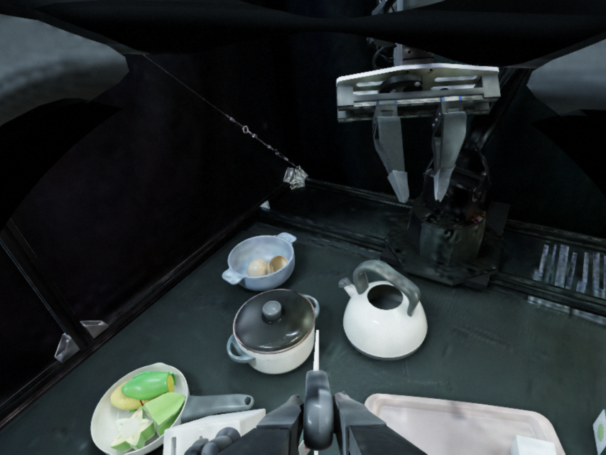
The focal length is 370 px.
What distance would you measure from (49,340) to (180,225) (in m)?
0.269

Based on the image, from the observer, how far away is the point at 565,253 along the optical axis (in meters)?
0.658

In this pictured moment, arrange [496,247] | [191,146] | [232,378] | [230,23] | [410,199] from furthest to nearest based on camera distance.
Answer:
[410,199] → [191,146] → [496,247] → [232,378] → [230,23]

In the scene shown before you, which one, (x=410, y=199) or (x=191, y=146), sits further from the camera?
(x=410, y=199)

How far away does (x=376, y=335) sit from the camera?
0.504 metres

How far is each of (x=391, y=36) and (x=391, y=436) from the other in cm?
11.6

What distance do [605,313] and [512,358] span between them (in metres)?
0.175

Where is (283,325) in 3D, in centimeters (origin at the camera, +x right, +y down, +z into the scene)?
(-2.6, 13.5, 50.6)

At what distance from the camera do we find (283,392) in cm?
50.0

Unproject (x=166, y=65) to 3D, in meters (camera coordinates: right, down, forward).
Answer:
(-0.223, -0.266, 0.610)

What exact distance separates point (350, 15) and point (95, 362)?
0.745m

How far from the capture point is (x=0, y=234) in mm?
453

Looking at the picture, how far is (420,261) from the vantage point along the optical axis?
0.640 metres

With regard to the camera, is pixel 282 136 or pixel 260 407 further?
pixel 282 136

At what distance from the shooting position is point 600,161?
0.046ft

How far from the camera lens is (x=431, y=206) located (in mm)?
643

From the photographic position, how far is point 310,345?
0.521 metres
